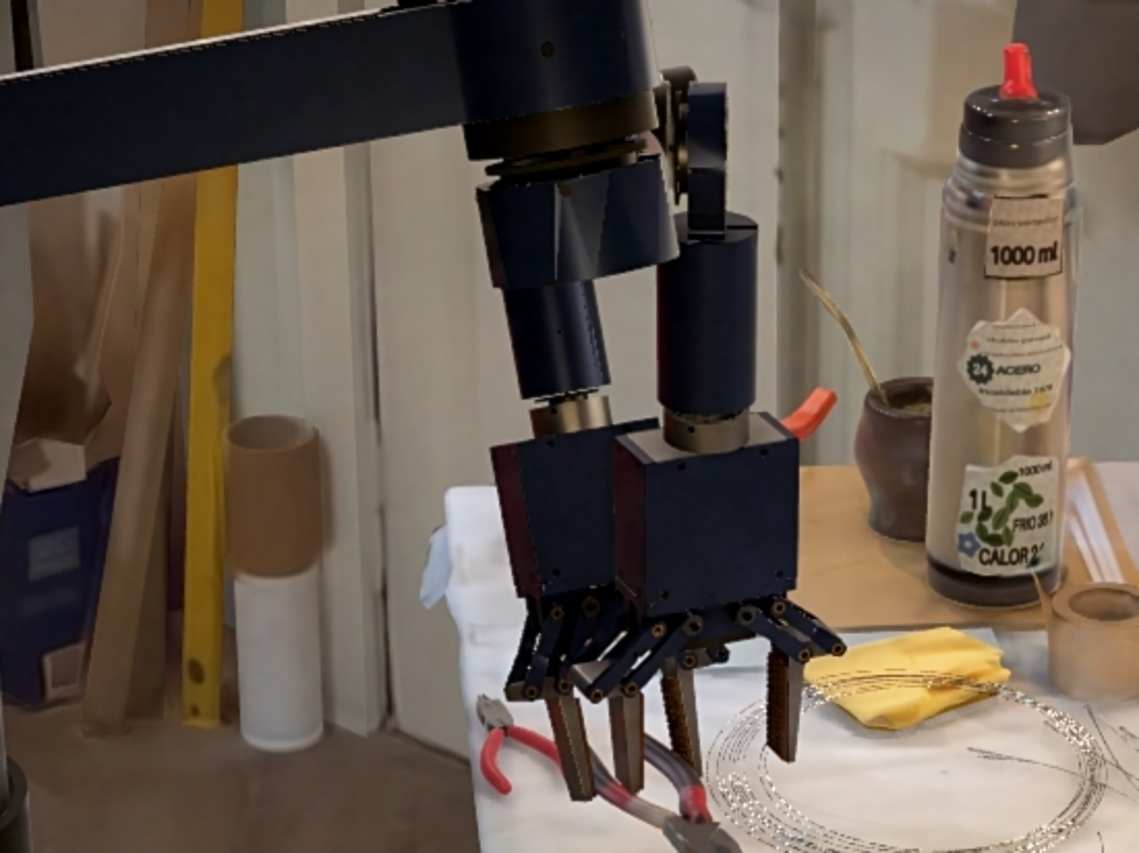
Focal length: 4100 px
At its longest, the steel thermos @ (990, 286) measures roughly 0.29 m.
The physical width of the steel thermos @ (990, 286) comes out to 0.08 m.
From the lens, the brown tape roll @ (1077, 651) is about 2.37 m away.
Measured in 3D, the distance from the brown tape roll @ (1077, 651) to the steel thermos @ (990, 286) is 0.22 m.
